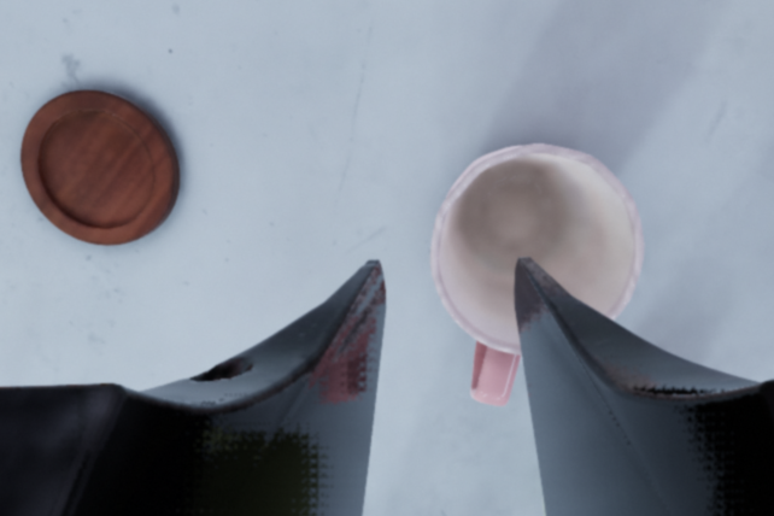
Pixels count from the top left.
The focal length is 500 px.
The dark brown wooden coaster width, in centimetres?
9.3 cm
